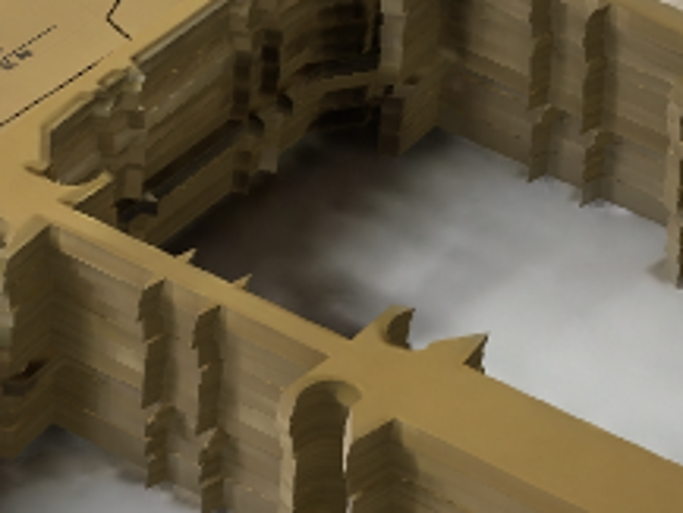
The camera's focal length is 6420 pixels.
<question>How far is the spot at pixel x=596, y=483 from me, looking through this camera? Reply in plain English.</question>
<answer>Estimated at 2.32 m.</answer>
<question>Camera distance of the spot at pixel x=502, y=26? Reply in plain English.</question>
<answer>Approximately 2.60 m.</answer>
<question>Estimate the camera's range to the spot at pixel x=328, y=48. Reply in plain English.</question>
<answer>Roughly 2.62 m from the viewpoint.</answer>
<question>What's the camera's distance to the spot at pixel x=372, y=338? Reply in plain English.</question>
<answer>Close to 2.38 m.</answer>
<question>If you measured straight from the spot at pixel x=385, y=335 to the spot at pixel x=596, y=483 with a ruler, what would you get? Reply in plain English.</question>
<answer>The distance is about 0.12 m.</answer>
